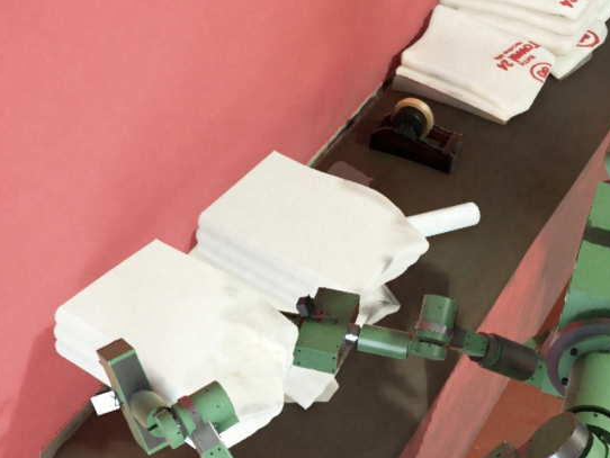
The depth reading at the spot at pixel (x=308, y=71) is 2.94 m.
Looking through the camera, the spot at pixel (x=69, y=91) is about 2.06 m away.
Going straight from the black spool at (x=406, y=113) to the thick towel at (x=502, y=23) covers 0.52 m.
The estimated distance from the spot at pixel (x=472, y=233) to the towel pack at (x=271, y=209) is 0.56 m.
